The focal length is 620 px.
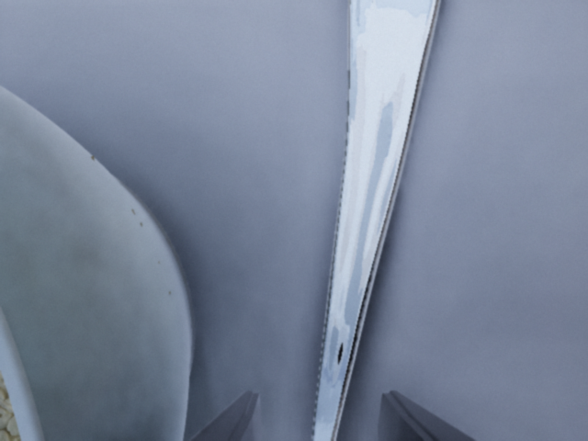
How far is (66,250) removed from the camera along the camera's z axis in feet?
0.28

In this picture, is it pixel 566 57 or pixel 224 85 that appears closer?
pixel 566 57

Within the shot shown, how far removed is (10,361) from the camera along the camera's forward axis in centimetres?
7.0

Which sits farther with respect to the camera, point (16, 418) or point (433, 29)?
point (433, 29)

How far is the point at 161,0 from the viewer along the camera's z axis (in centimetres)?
14.1

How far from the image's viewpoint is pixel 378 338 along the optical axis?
13.4 cm

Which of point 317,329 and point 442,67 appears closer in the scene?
point 442,67

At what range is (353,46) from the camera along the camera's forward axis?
0.401ft

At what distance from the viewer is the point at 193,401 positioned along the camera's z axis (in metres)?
0.16

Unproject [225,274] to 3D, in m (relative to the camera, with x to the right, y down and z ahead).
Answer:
(-0.016, 0.013, 0.147)

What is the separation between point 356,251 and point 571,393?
0.163 ft

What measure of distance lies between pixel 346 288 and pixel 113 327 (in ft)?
0.17

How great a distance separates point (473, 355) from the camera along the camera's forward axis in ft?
0.41

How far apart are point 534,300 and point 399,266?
27 mm

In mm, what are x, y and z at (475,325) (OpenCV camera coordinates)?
(37, 21, 124)

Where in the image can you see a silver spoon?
(365, 190)

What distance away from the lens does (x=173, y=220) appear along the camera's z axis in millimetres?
151
